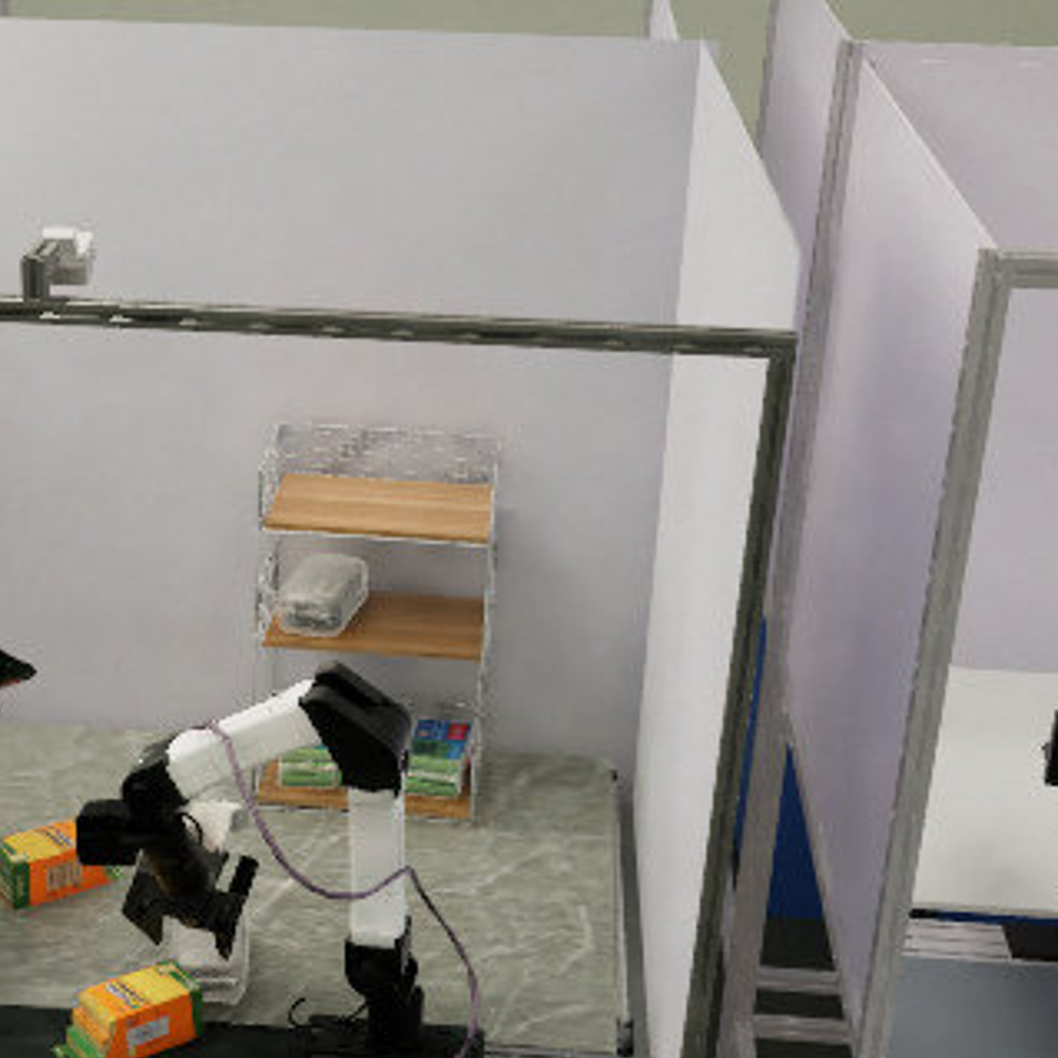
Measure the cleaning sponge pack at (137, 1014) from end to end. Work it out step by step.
Real span ≈ 16.2 cm
Opposite edges: (66, 1040), (201, 991)
Span in pixels = √((201 - 66)² + (1040 - 991)²) = 144 px
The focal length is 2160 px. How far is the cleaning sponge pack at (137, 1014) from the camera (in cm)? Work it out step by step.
Distance = focal length × real span / span in pixels = 2160 × 16.2 / 144 = 243.0 cm
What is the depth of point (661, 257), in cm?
277.1
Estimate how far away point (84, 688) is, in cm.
313.3
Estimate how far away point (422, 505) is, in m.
2.832
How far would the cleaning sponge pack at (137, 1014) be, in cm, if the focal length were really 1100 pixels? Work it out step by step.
Distance = focal length × real span / span in pixels = 1100 × 16.2 / 144 = 123.8 cm
